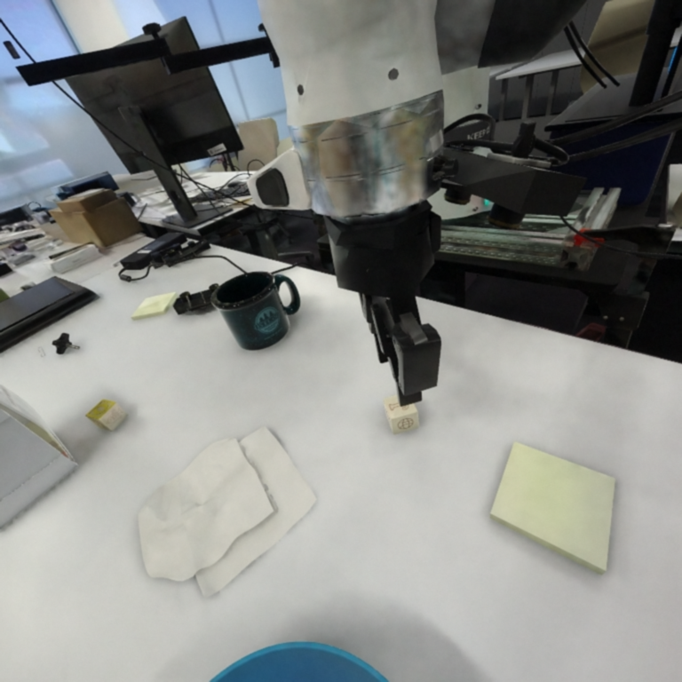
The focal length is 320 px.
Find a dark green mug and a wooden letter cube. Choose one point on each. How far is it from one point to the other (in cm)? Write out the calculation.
Dark green mug: at (251, 294), depth ≈ 55.3 cm
Wooden letter cube: at (407, 419), depth ≈ 33.8 cm
Difference in the image plane ≈ 27.6 cm
Depth difference = 55.3 − 33.8 = 21.5 cm
Straight-line distance = √(difference in the image plane² + depth difference²) = √(27.6² + 21.5²) = 35.0 cm
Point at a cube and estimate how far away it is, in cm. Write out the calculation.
Location: (107, 421)
Opposite edges: (96, 404), (118, 426)
Apparent size = √((118 − 96)² + (426 − 404)²) = 31 px
Real size ≈ 4.1 cm
Distance from the camera = focal length × real size / apparent size = 320 × 4.1 / 31 = 42.3 cm
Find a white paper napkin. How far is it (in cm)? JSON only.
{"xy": [232, 501], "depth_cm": 32.5}
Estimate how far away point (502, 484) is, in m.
0.282
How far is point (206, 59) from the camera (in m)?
0.636
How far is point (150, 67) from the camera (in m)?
0.992
